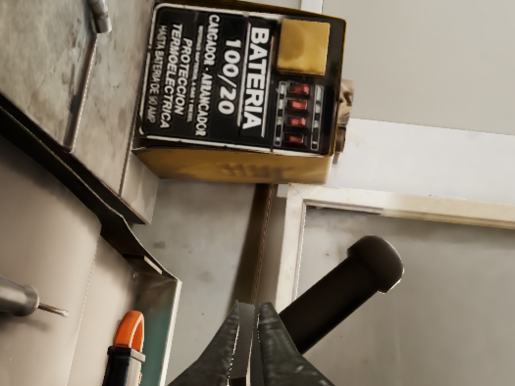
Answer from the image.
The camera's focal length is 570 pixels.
Compared with the jaws, the point at (319, 300) is off to the right.
Compared with the jaws, the point at (52, 155) is off to the left.
Ignoring sideways offset, the point at (319, 300) is ahead of the fingertips along the tool axis by 0.008 meters.
The picture puts the point at (52, 155) at a depth of 0.369 meters.
